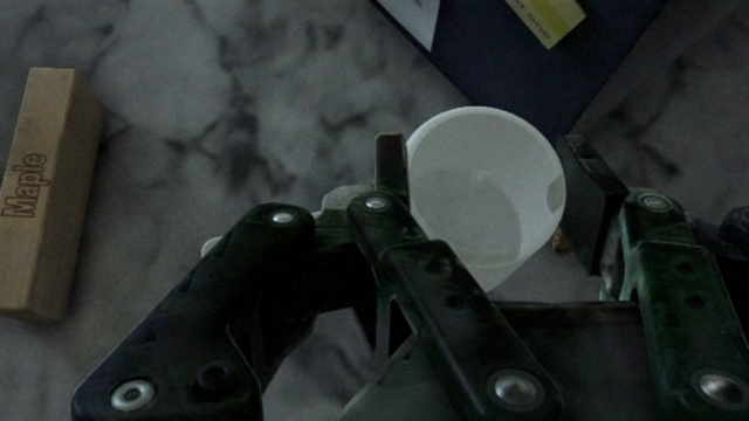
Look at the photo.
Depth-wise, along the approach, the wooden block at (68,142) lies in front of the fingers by 2 centimetres.
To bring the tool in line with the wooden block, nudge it left.
